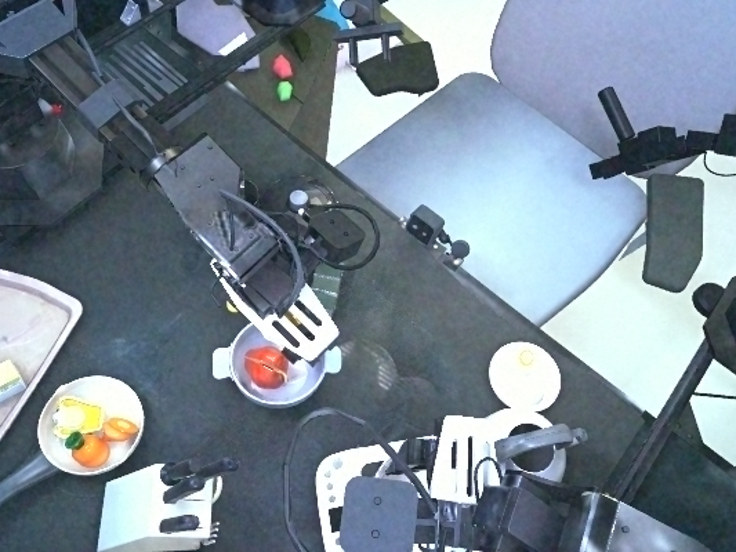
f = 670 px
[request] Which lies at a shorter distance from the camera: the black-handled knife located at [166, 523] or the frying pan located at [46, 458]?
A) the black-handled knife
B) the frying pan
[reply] A)
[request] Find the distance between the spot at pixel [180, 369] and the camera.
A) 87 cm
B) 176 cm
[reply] A)
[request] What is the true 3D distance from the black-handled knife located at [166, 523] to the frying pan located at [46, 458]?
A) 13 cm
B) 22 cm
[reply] B)
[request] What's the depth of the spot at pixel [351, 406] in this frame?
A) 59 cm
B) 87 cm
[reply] B)
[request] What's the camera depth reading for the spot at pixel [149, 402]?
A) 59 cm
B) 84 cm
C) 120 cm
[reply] B)
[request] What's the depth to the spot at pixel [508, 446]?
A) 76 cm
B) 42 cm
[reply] A)
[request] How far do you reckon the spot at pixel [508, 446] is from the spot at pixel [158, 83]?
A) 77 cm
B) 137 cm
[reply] A)
